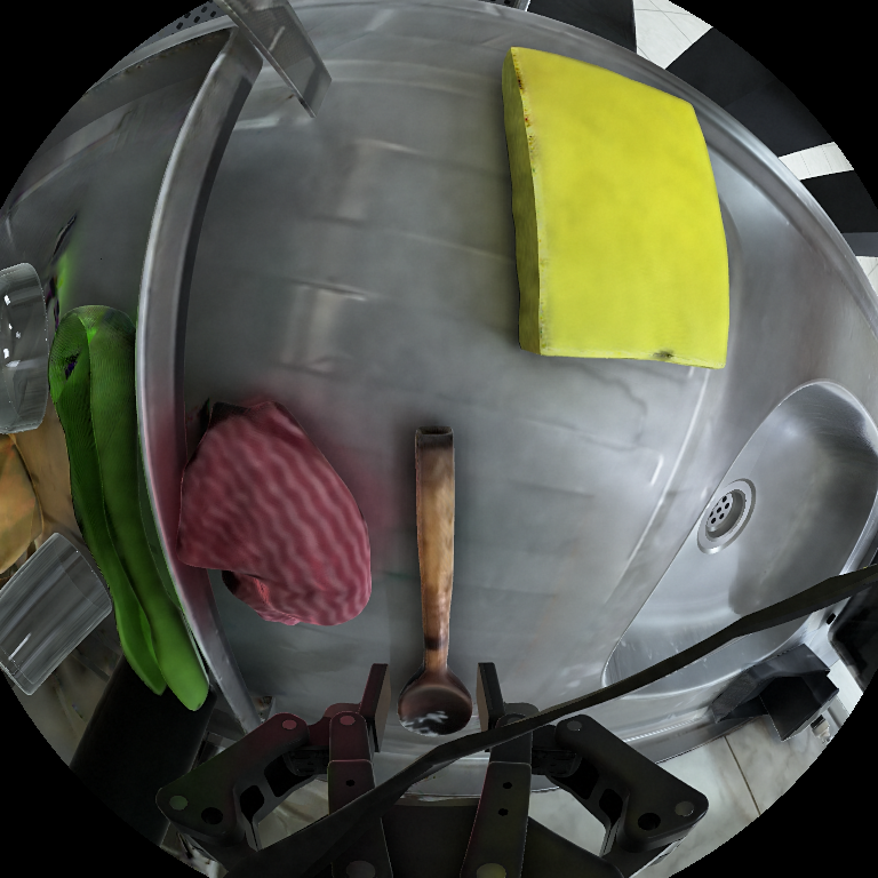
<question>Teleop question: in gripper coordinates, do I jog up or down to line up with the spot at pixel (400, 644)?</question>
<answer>Down.</answer>
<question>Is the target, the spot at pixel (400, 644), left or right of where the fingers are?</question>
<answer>Left.</answer>
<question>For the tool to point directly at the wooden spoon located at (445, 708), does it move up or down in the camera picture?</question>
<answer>Down.</answer>
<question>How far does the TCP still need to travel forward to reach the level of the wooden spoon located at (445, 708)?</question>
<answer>~7.2 cm.</answer>
